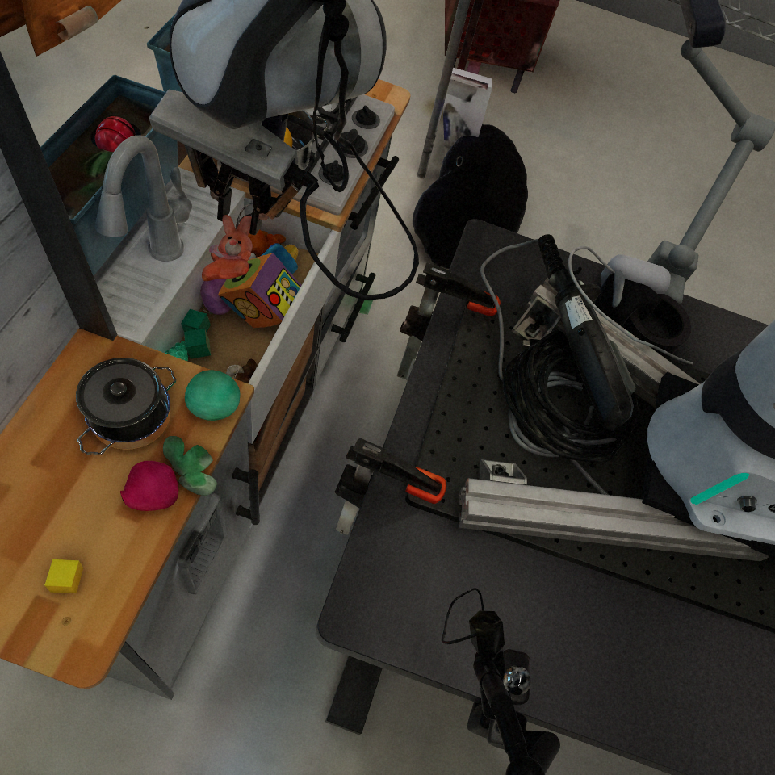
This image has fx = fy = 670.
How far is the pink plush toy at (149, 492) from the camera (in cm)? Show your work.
True span ≈ 5.9 cm
Endpoints: (149, 461), (149, 511)
Span in the image = 511 − 461 = 50 px
Distance from the camera = focal length × true span / span in the image = 670 × 5.9 / 50 = 79.1 cm
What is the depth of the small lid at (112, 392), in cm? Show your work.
True span ≈ 9.8 cm
Endpoints: (76, 392), (161, 392)
Span in the image = 161 − 76 = 85 px
Distance from the camera = focal length × true span / span in the image = 670 × 9.8 / 85 = 77.2 cm
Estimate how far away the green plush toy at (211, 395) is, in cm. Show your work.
True span ≈ 6.7 cm
Endpoints: (184, 395), (240, 395)
Span in the image = 240 − 184 = 56 px
Distance from the camera = focal length × true span / span in the image = 670 × 6.7 / 56 = 80.2 cm
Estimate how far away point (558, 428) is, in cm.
73.7
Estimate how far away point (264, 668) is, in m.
1.248
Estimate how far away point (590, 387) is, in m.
0.745
